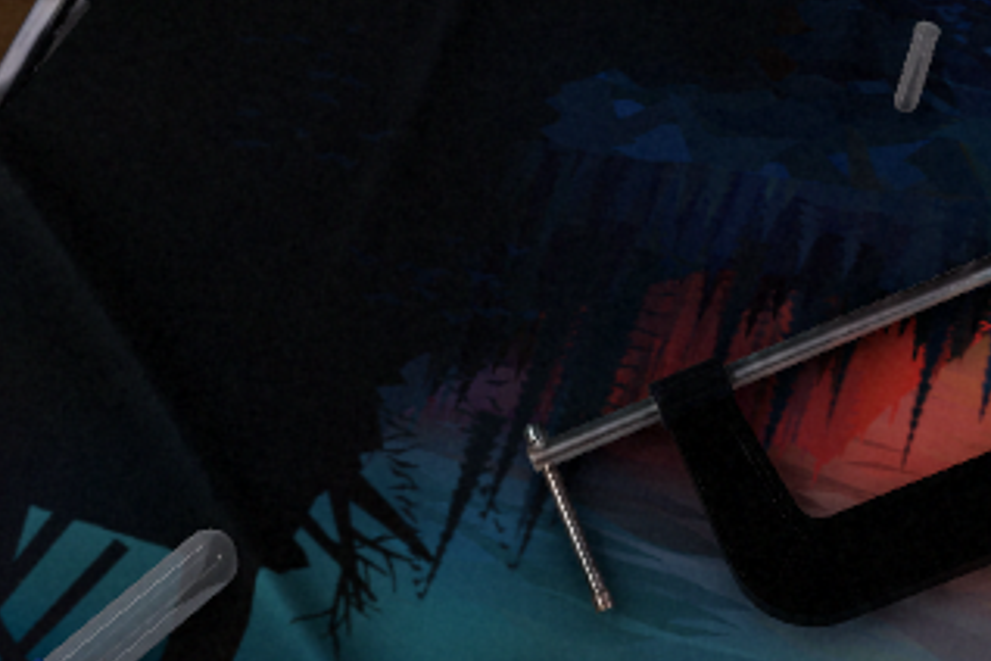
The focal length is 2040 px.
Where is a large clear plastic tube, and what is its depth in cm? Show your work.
Location: (191, 578)
Edge pixels: (128, 589), (166, 636)
Size in the image = sqrt((166 - 128)^2 + (636 - 589)^2) = 60 px
Real size ≈ 2.8 cm
Depth = focal length * real size / size in the image = 2040 * 2.8 / 60 = 95.2 cm
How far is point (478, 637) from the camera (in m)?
0.931
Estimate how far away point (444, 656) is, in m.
0.927
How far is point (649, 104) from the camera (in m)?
1.088
